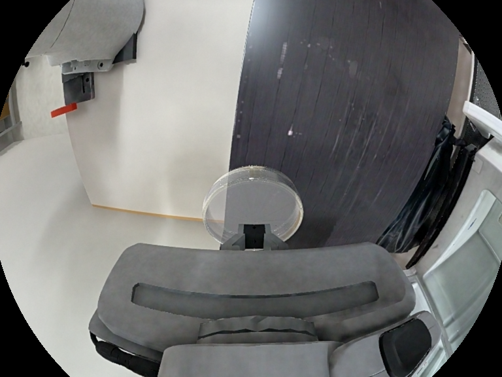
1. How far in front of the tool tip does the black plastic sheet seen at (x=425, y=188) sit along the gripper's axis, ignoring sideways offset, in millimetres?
26 millimetres along the approach axis.
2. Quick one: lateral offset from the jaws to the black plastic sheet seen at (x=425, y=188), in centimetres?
Should be 26.3 centimetres to the right.
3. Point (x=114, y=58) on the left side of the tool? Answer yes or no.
yes
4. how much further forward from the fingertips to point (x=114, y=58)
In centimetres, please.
Roughly 10.9 centimetres.
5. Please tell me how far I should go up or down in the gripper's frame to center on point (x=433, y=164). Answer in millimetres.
Move the gripper 72 millimetres up.
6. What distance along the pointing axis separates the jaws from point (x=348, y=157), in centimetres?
0.9 centimetres forward.
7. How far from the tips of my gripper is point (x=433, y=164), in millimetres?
About 258 millimetres.
